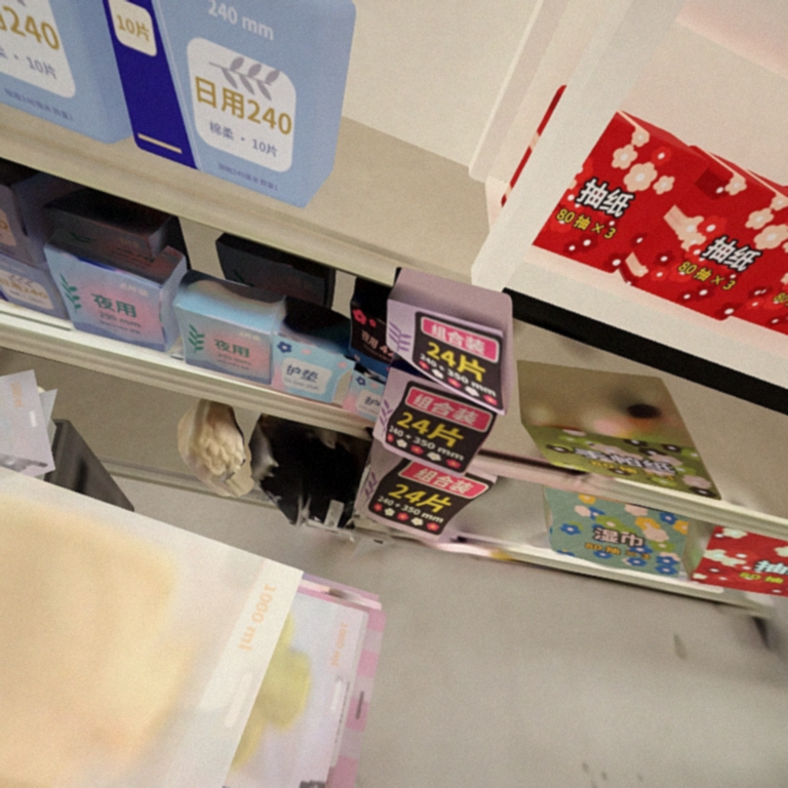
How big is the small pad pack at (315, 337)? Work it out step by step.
Physical size: about 13.5 cm
Edges: (301, 395), (324, 306)
Apparent size = sqrt((324 - 301)^2 + (395 - 306)^2) = 92 px
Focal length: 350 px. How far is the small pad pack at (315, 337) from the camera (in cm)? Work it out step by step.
Distance from the camera = focal length * physical size / apparent size = 350 * 13.5 / 92 = 51.4 cm
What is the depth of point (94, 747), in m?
0.23
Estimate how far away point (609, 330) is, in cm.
82.9
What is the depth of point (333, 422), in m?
0.57
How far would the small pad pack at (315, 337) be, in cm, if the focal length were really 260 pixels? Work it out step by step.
Distance from the camera = focal length * physical size / apparent size = 260 * 13.5 / 92 = 38.2 cm
